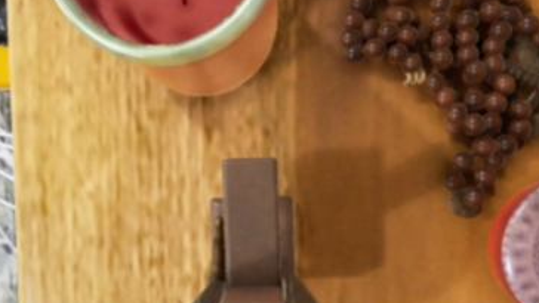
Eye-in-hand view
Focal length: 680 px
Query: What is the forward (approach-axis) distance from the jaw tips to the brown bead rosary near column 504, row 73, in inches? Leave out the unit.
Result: 6.3
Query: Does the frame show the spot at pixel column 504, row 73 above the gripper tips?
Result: yes
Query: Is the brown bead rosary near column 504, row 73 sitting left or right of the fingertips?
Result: right
